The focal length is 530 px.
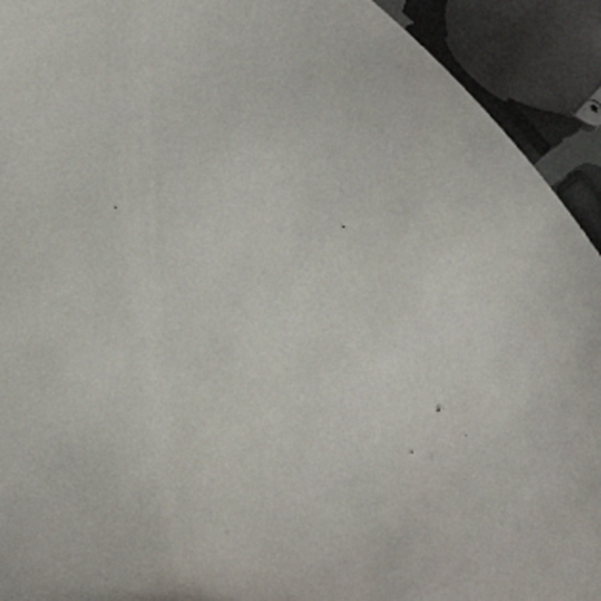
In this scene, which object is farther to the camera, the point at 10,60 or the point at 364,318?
the point at 10,60

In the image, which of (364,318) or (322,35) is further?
(322,35)

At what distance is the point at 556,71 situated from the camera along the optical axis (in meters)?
0.340

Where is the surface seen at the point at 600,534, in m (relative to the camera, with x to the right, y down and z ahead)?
(0.159, 0.115, 0.225)

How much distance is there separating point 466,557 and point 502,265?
14.4cm

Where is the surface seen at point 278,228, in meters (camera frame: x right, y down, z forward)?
(-0.010, -0.034, 0.249)

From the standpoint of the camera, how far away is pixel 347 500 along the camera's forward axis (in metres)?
0.220

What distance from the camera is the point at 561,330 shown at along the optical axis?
250 millimetres

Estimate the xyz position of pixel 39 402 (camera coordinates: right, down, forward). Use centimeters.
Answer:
(-12.0, 4.5, 21.9)

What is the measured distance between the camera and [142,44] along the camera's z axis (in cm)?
27.1

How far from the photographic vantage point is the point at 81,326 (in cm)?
22.9

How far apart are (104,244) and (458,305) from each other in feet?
0.563

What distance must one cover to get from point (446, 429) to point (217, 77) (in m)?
0.214

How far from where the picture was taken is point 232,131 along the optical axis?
26.0 centimetres

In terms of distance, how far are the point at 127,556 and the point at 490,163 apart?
0.267 m

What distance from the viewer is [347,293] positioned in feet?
0.799

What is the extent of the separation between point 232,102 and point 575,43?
0.246 meters

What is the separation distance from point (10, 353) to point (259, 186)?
0.473 ft

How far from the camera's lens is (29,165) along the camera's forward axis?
0.248m

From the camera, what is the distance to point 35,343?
226 millimetres

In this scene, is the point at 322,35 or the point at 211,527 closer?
the point at 211,527
